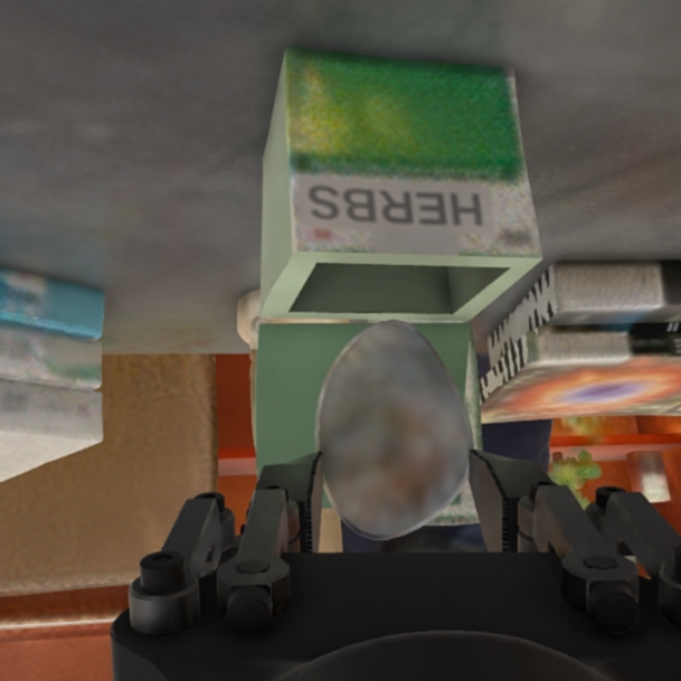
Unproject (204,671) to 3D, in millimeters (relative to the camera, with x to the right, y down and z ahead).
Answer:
(-18, 44, 109)

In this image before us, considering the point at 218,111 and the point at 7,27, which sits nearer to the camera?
the point at 7,27

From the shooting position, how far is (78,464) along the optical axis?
1.048 m

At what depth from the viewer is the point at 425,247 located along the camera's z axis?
0.256 meters

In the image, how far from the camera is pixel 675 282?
459 millimetres

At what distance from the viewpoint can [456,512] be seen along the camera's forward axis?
0.471 meters

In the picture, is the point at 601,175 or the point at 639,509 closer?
the point at 639,509

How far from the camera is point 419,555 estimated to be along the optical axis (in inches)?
5.60

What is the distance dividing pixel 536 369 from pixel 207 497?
35.9 cm

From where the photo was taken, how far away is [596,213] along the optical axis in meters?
0.403

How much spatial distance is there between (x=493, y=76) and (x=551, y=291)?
198 millimetres

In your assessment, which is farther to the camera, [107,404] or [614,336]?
[107,404]

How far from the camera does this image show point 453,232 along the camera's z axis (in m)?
0.260

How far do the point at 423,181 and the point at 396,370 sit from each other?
0.069m

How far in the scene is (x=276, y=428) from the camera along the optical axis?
31.8cm

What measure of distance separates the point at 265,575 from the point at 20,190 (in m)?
0.277

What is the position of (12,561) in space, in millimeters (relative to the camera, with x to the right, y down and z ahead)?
(-410, 277, 1033)

